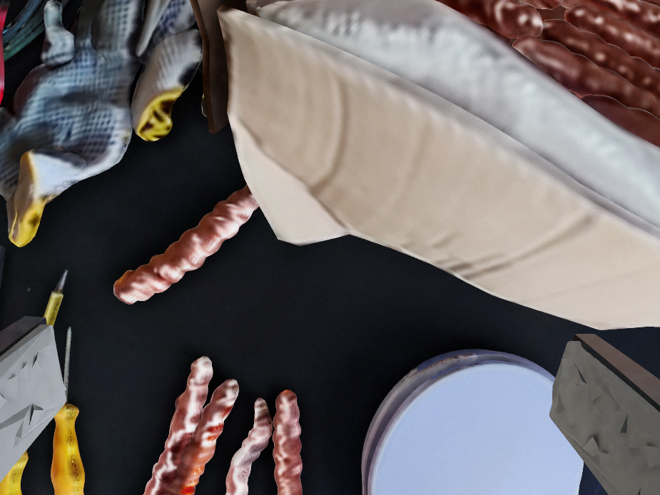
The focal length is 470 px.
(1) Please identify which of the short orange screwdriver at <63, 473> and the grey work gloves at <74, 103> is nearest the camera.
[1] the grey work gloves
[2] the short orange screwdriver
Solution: 2
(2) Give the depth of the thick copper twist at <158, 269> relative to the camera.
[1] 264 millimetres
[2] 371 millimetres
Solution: 1
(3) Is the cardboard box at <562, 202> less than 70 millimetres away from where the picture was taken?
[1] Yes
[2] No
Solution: 2
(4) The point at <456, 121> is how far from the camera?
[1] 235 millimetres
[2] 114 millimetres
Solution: 2
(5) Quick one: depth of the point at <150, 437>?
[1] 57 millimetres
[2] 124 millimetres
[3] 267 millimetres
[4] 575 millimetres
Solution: 3
